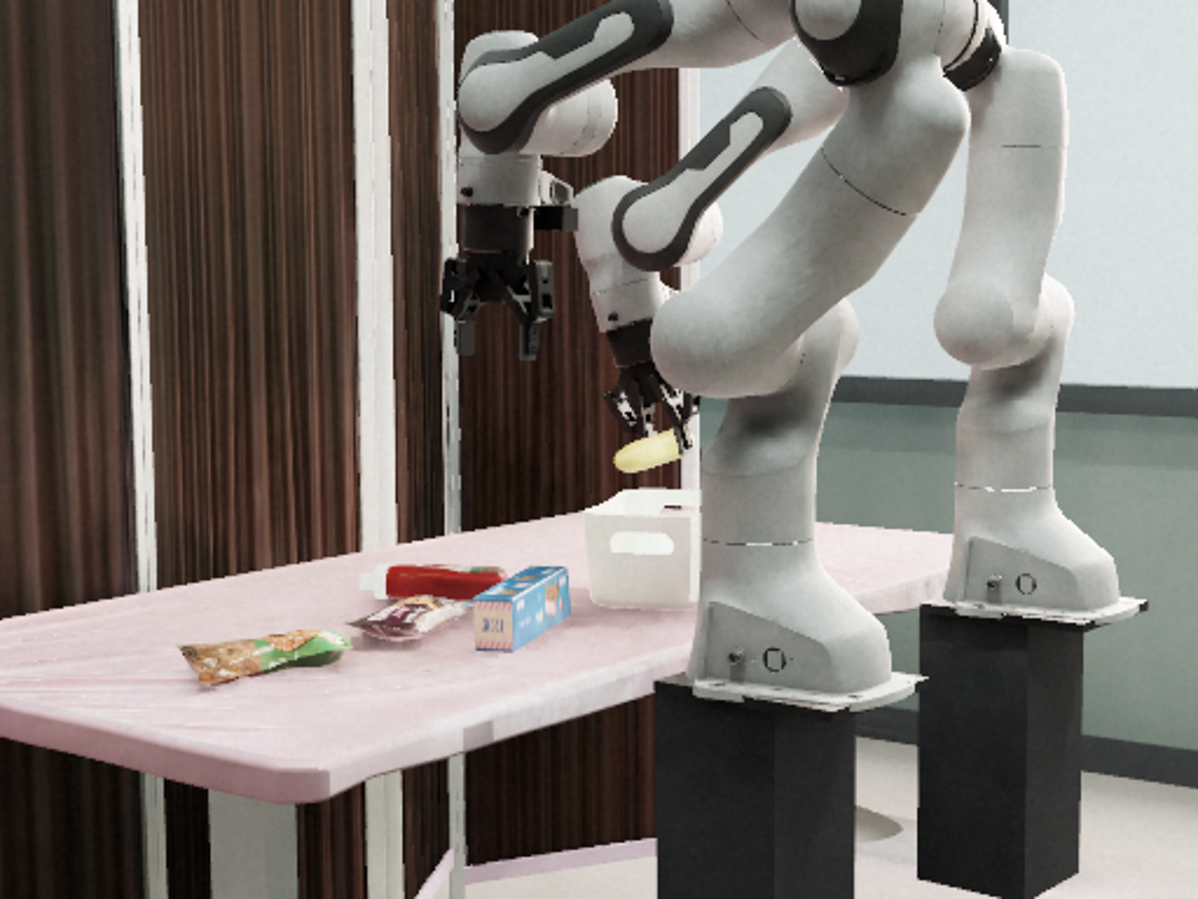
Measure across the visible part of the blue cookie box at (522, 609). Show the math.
True size ≈ 7.2 cm
Opposite edges: (505, 580), (537, 636)
Size in pixels = √((537 − 505)² + (636 − 580)²) = 64 px
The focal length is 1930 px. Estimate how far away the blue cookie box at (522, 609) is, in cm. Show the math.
Distance from the camera = focal length × true size ÷ size in pixels = 1930 × 7.2 ÷ 64 = 217.1 cm
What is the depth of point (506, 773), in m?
3.252
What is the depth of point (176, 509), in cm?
249.5
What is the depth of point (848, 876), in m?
1.902
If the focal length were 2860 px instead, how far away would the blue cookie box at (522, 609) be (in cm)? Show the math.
Distance from the camera = focal length × true size ÷ size in pixels = 2860 × 7.2 ÷ 64 = 321.8 cm
